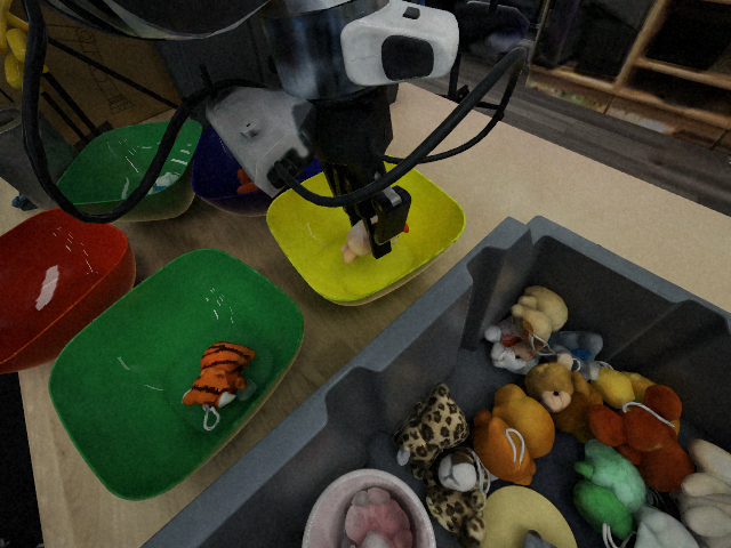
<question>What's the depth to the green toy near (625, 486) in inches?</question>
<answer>9.3 inches.</answer>
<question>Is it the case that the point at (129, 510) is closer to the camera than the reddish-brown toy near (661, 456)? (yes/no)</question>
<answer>No.</answer>
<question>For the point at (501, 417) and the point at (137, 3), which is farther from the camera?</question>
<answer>The point at (501, 417).</answer>
